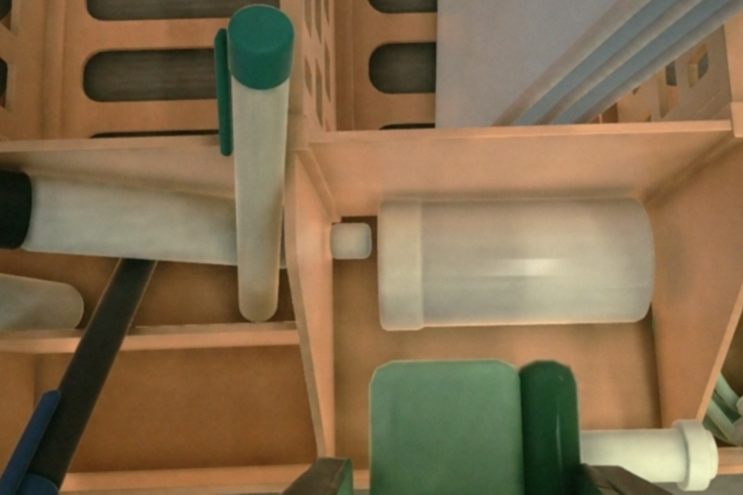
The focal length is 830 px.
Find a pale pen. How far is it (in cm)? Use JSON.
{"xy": [259, 30], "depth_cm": 11.4}
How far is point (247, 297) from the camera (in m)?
0.18
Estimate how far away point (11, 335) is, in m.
0.17
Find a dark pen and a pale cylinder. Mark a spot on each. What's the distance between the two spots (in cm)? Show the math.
Dark pen: pixel (42, 437), depth ≈ 13.3 cm
Pale cylinder: pixel (461, 241), depth ≈ 17.9 cm
Difference across the image ≈ 7.5 cm
Depth difference = 17.9 - 13.3 = 4.6 cm
Total distance = √(difference across the image² + depth difference²) = √(7.5² + 4.6²) = 8.8 cm
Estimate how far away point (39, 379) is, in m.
0.22
